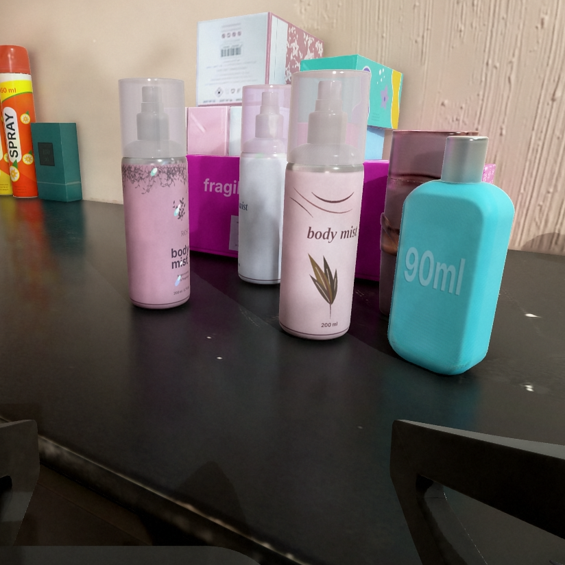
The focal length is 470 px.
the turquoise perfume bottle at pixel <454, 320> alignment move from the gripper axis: right 13.6 centimeters; down 1.1 centimeters
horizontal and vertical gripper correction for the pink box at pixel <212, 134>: left 0.7 centimeters; up 12.6 centimeters
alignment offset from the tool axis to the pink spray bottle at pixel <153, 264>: left 5.1 centimeters; up 0.6 centimeters
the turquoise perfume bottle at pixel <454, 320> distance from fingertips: 20.8 centimeters
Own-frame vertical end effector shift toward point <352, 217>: up
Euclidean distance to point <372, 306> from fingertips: 31.2 centimeters
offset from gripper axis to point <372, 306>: right 12.9 centimeters; down 3.2 centimeters
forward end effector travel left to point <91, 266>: 39.3 centimeters
